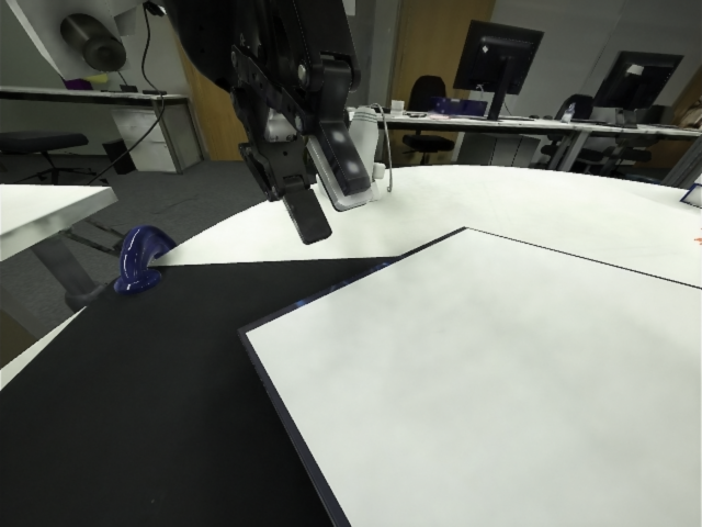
The range from the camera to pixel (128, 6) is 13.8 cm.
The z-distance from the camera to pixel (202, 359) is 14.3 cm.
The blue clamp located at (137, 258) sits 18.8 cm from the camera.
The camera sees pixel (595, 303) at a depth of 13.8 cm.
Pixel (504, 523) has a depth from the camera of 6.3 cm.
When pixel (457, 513) and pixel (228, 384) are compared by camera distance, the farther is pixel (228, 384).
